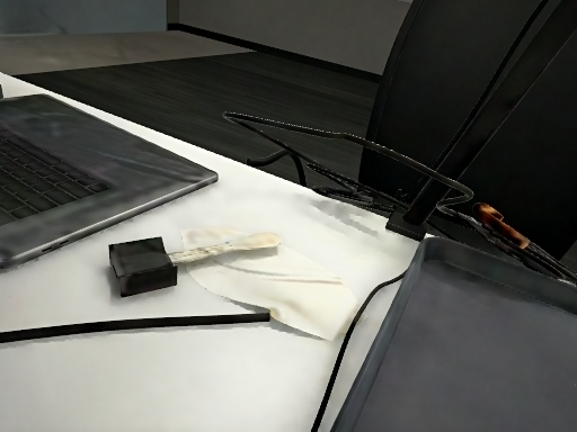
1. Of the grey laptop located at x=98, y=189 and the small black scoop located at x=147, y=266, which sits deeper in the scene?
the grey laptop
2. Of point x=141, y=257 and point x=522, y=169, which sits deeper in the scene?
point x=522, y=169
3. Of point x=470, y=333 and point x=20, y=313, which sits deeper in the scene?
point x=470, y=333
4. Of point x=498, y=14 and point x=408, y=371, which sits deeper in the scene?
point x=498, y=14
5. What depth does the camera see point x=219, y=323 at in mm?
approximately 304 millimetres
